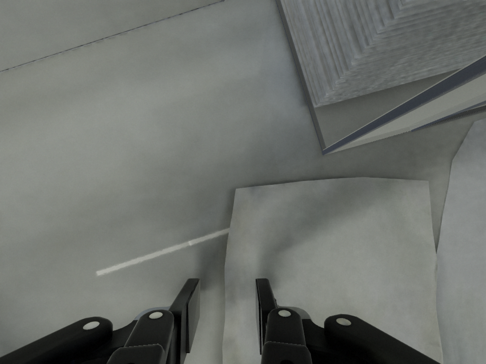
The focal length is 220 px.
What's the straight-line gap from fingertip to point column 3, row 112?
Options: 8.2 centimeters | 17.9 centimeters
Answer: 17.9 centimeters
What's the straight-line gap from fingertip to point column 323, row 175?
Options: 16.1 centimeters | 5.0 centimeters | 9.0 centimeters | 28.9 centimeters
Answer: 9.0 centimeters
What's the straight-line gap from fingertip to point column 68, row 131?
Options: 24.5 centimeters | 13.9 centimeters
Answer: 13.9 centimeters
